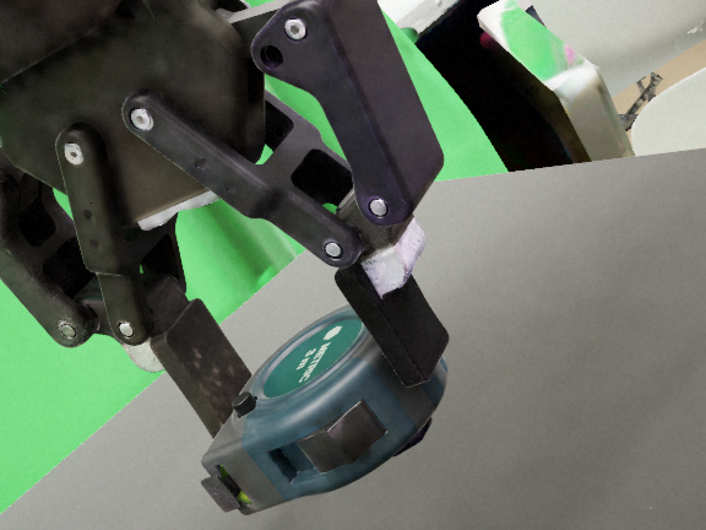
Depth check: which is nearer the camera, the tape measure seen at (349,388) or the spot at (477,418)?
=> the tape measure seen at (349,388)
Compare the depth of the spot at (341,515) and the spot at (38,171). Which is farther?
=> the spot at (341,515)
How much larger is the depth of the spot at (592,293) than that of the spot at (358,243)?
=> 21.3 cm
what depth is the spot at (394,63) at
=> 32.2 cm
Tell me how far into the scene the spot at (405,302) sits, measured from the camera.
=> 35.1 cm
